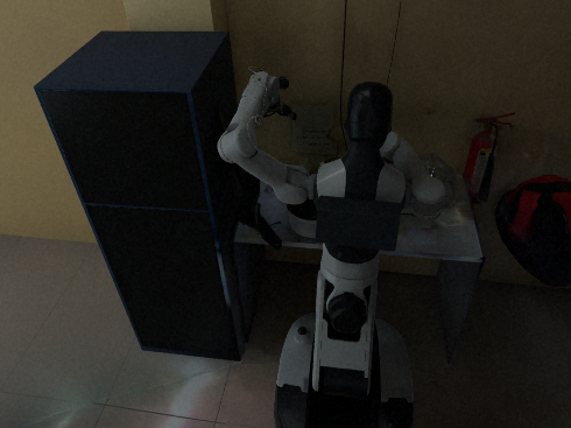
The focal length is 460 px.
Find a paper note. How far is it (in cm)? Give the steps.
Location: (307, 139)
Edges: (292, 129), (329, 130)
Size in pixels = sqrt((329 - 292)**2 + (130 - 129)**2) = 37 px
Physical size ~ 19.7 cm
Distance = focal length * physical size / size in pixels = 460 * 19.7 / 37 = 244.9 cm
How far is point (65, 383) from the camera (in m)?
2.503
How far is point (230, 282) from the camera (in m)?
2.203
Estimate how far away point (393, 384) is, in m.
2.036
